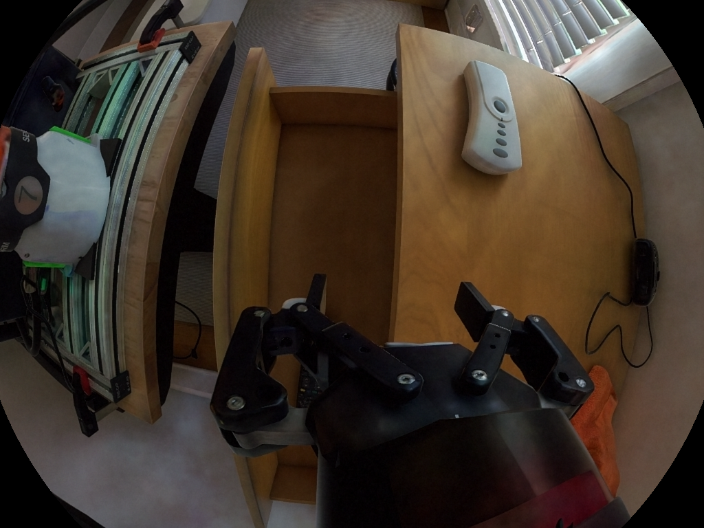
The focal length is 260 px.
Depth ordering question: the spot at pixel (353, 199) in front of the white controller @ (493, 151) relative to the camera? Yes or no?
no
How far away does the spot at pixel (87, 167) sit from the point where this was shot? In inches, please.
Close to 6.4 inches.
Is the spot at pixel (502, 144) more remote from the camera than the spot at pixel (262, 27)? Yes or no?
no
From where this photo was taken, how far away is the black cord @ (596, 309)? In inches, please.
It's roughly 8.4 inches from the lens.
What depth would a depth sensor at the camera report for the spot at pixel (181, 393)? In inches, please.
I'd estimate 30.9 inches.
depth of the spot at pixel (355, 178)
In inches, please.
The spot at pixel (355, 178) sits about 17.2 inches away.
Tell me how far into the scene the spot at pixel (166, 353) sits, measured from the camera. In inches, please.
12.1 inches from the camera.
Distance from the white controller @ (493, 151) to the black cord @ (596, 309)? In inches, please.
9.1 inches or so.
